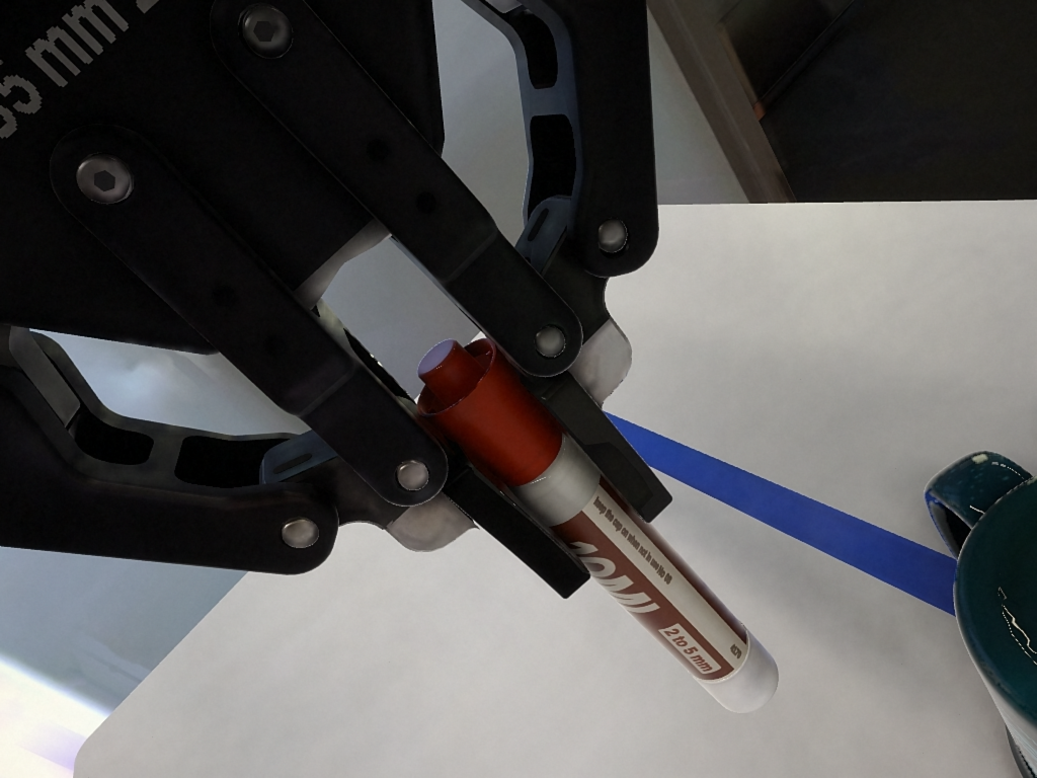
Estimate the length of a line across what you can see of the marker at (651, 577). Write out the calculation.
True span ≈ 1.6 cm
Opposite edges: (622, 606), (677, 553)
Span in pixels = √((677 − 622)² + (606 − 553)²) = 76 px
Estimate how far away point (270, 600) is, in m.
0.626
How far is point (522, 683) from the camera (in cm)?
39.6
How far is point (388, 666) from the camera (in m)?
0.473
